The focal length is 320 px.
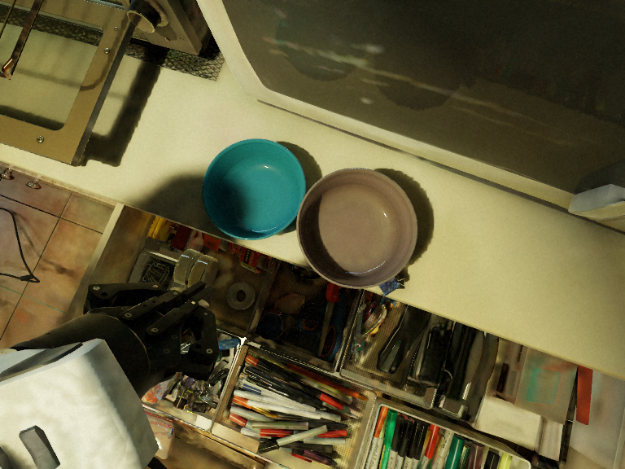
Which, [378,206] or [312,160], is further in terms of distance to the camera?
[312,160]

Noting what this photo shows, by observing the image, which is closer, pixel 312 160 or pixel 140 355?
pixel 140 355

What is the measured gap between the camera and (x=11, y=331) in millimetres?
1352

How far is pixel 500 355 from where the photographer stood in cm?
49.8

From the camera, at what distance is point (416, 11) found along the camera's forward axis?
0.195 meters

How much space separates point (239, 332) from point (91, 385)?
16.73 inches

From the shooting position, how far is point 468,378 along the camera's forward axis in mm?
474

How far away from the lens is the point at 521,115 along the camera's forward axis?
0.791ft

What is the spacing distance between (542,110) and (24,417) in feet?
1.118

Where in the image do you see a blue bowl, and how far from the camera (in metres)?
(260, 177), 0.399 metres

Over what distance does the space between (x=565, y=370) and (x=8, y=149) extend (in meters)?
0.816

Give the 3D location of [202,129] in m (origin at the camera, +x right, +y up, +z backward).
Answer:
(-0.144, 0.137, -0.422)

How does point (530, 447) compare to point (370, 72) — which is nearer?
point (370, 72)

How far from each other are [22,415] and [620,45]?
1.097 feet

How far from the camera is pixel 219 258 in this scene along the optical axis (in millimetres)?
599

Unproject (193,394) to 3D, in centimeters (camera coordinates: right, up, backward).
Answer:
(-19.7, -26.5, -53.3)

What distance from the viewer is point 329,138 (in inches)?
16.05

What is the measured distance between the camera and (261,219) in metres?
0.389
